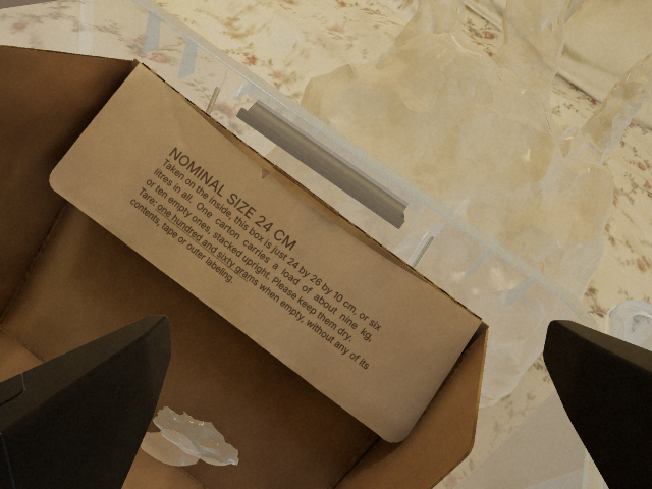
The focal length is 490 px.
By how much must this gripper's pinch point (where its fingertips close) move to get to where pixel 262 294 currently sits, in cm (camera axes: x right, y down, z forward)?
(-4.6, 0.9, 18.6)

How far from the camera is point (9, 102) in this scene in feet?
0.901

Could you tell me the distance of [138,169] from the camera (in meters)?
0.302

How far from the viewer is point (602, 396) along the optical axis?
0.301ft

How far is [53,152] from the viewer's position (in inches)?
12.33

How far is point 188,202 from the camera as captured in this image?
0.990 ft

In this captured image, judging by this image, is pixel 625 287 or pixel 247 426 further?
pixel 625 287

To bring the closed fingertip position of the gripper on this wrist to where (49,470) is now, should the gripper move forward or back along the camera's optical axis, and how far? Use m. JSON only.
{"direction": "back", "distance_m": 0.045}

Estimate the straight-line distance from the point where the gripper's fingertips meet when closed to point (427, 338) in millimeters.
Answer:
193

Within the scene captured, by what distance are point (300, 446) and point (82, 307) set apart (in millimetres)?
186

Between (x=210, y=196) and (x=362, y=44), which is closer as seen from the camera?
(x=210, y=196)

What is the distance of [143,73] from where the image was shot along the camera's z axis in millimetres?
307

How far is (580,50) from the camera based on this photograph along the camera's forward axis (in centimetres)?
118.2

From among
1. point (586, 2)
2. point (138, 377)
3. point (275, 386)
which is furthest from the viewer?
point (586, 2)

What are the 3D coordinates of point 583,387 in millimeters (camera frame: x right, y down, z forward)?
(51, 28, 97)

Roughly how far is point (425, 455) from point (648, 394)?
7.54 inches

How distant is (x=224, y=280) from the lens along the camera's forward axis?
29.9 cm

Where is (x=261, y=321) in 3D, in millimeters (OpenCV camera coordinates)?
(-39, 47, 298)

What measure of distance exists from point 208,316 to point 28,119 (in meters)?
0.162

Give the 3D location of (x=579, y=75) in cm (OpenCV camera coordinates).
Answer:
(61.8, -41.1, 119.9)

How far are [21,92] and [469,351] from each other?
0.299 meters

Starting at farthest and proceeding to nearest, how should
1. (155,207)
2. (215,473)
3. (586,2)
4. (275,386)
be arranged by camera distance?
(586,2) > (215,473) > (275,386) > (155,207)

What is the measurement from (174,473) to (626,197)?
0.941 meters

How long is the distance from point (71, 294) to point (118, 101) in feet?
0.479

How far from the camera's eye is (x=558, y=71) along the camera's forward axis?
121.6 centimetres

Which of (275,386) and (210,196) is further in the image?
(275,386)

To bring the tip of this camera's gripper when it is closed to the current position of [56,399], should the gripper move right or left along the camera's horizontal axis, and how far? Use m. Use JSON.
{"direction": "left", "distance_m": 0.045}
